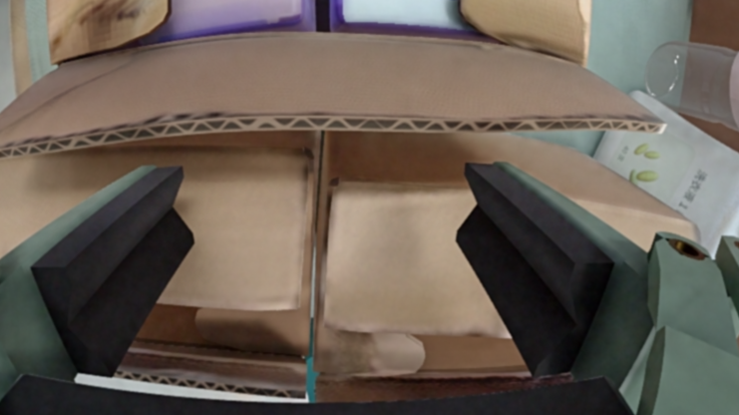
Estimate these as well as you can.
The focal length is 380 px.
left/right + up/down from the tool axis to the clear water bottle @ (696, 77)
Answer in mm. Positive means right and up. [+273, +67]
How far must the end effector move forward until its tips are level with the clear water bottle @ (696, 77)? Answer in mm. 115
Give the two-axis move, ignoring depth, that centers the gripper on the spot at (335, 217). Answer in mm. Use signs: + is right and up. [+3, -21]
